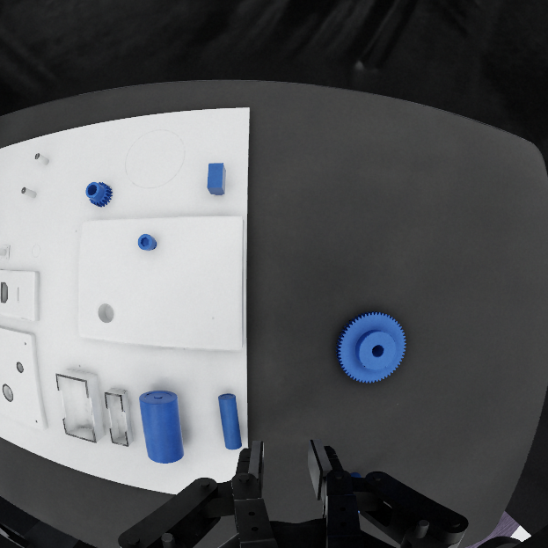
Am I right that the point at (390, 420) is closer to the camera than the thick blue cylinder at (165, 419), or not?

No

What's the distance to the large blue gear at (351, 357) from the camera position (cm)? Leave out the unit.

23.4

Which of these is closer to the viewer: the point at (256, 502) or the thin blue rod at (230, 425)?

point at (256, 502)

